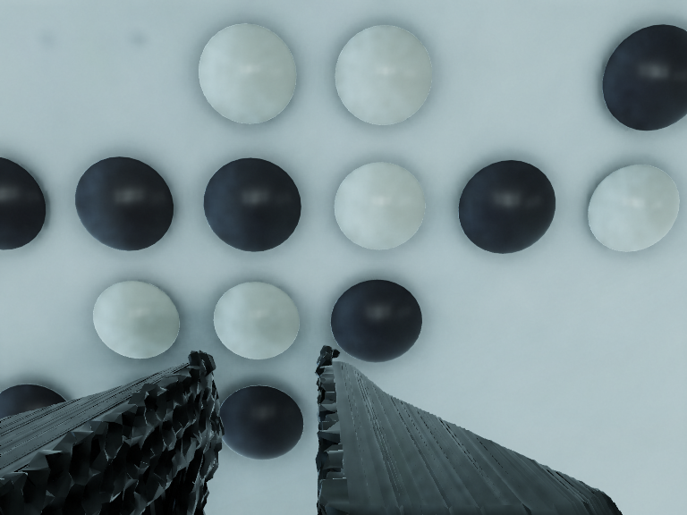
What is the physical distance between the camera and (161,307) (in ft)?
0.450

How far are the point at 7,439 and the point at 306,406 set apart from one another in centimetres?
9.0

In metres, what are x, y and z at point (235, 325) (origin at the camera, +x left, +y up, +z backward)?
(0.021, -0.013, -0.137)

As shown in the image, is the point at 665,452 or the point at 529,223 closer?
the point at 529,223

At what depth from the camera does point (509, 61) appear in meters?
0.125

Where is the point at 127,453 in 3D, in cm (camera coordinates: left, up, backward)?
(2.4, -2.2, -7.8)

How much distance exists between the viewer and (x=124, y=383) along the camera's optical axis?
0.148 metres

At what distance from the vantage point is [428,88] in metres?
0.124

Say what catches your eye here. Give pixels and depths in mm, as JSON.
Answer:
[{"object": "black go stone", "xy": [249, 423], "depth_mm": 144}, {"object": "white go stone", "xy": [368, 82], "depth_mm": 120}]

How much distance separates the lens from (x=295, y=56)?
12.5cm

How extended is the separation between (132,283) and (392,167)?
5.5 cm

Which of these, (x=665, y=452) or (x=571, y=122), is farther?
(x=665, y=452)

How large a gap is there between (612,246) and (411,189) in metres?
0.041

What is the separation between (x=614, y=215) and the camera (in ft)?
0.426

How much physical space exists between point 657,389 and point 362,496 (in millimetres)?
120

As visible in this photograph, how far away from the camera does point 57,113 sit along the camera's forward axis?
0.128 meters

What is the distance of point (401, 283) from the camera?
14.0cm
